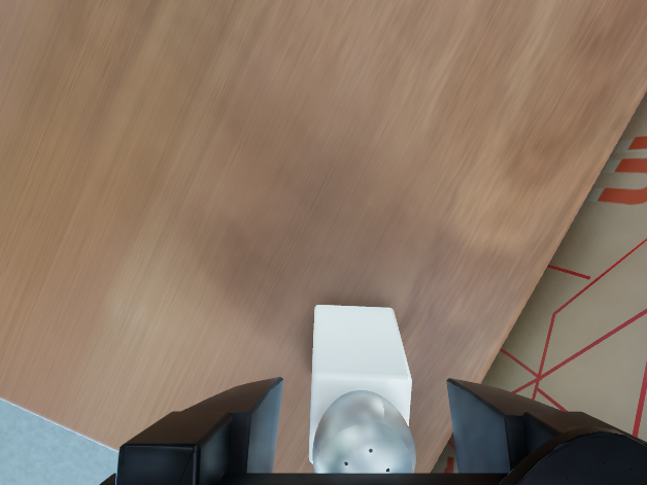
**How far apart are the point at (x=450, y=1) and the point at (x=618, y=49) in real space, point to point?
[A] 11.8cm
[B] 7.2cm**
[B]

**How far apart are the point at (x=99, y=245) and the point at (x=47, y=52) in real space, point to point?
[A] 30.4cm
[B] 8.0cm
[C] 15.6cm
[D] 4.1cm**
[B]

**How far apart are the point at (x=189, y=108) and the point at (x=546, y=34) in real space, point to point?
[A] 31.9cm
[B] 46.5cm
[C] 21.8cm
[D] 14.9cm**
[D]

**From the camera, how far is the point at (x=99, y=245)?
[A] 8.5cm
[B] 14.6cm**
[B]

